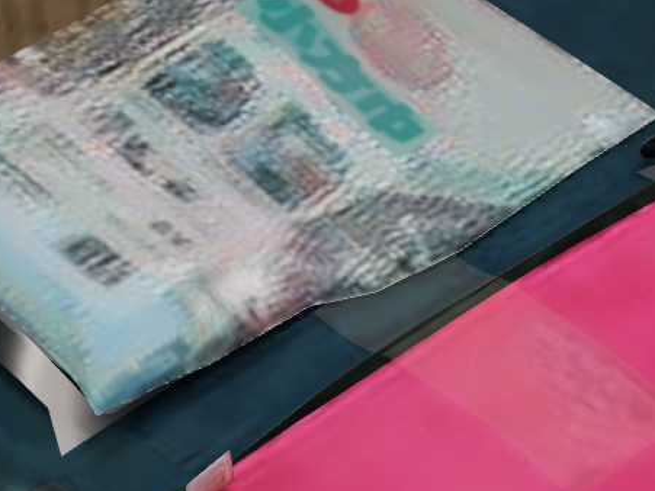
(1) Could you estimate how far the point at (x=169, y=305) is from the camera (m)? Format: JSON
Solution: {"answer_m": 1.070}
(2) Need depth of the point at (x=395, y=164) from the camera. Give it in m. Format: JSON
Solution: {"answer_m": 1.145}
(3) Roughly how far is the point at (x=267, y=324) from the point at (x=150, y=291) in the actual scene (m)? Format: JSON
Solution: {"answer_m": 0.042}
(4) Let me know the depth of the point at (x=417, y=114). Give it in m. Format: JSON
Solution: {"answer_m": 1.166}
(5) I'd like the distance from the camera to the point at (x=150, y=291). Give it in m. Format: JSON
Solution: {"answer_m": 1.075}
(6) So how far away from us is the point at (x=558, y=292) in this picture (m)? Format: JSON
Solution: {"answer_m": 1.094}
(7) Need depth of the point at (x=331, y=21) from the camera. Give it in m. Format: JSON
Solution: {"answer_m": 1.191}
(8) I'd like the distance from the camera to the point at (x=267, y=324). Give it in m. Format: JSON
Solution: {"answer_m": 1.089}
